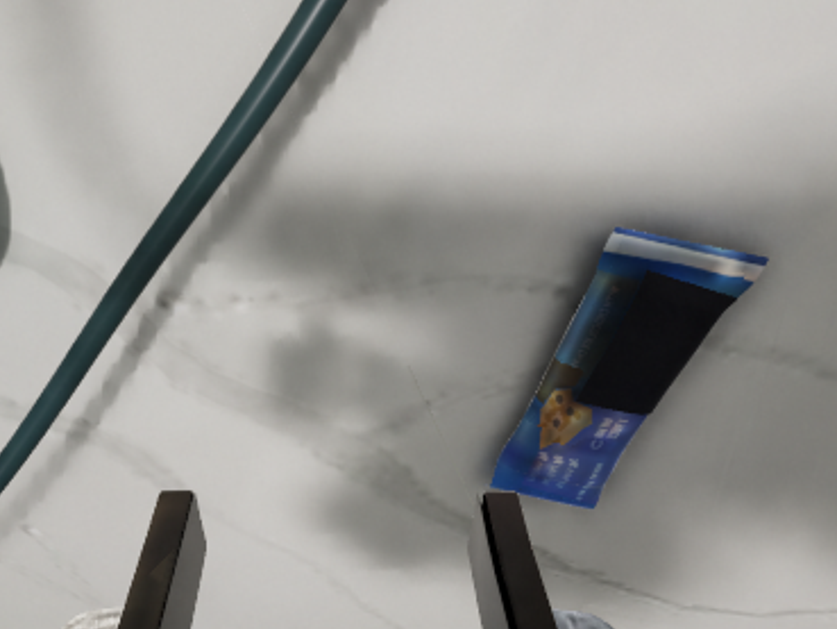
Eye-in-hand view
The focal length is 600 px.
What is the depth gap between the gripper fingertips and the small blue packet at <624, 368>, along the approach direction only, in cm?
Estimated 8.1 centimeters.
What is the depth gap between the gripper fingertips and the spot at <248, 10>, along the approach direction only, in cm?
Estimated 11.5 centimeters.
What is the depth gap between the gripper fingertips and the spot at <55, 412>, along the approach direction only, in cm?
Estimated 5.6 centimeters.
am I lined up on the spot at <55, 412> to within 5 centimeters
no
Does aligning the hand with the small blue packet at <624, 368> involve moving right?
yes
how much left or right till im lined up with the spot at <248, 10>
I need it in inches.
1.0 inches left or so.
